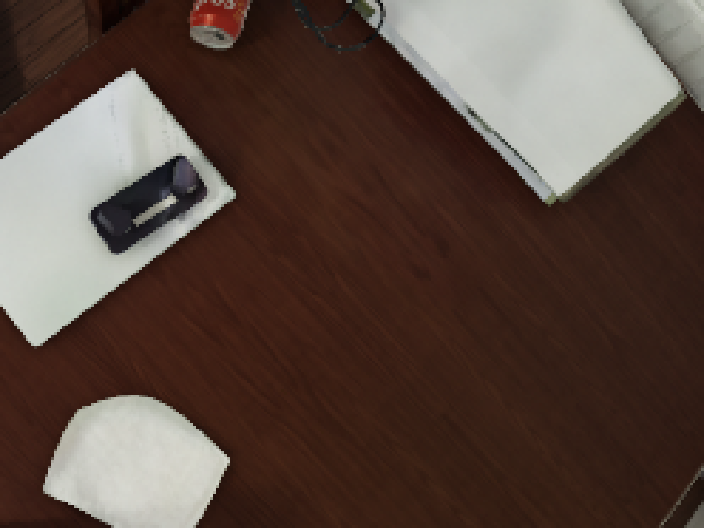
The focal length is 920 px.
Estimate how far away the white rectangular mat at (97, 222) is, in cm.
108.3
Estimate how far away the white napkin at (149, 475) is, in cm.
104.8
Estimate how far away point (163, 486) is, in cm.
98.6
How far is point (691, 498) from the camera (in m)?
1.927
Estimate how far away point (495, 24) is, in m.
1.096
